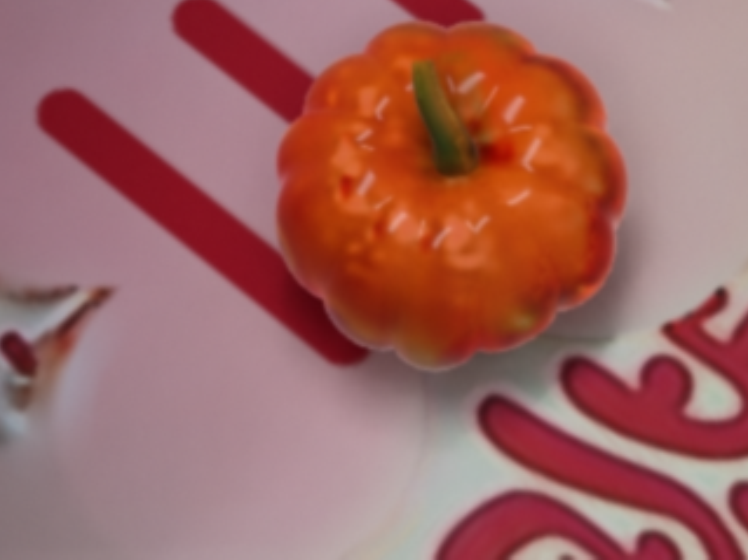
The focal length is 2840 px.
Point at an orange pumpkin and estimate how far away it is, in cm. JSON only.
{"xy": [510, 226], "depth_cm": 67.8}
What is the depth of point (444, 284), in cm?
67.4
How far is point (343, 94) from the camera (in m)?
0.692
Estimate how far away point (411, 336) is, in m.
0.682
